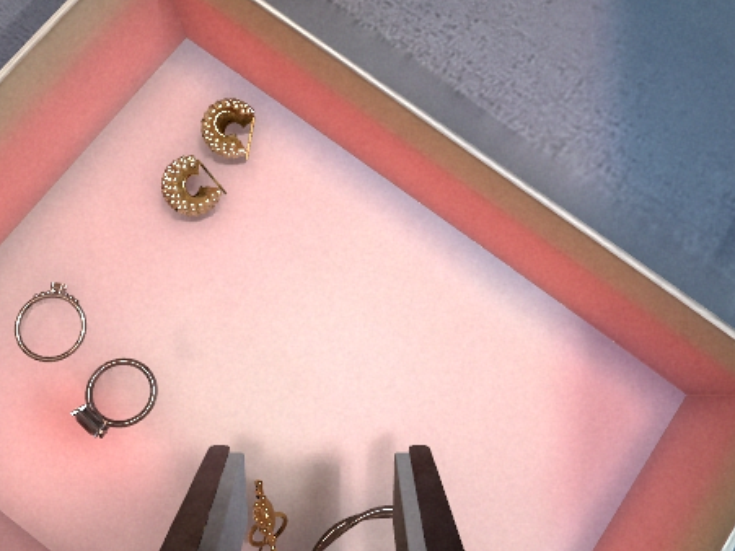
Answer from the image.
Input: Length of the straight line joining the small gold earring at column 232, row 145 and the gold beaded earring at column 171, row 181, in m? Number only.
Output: 0.021
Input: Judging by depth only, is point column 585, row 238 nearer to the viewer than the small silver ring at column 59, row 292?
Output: yes
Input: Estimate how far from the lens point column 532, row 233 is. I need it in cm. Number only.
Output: 16.6
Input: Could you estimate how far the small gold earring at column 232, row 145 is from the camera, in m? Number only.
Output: 0.183
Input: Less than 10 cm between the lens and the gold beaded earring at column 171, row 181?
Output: no
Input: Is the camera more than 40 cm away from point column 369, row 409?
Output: no
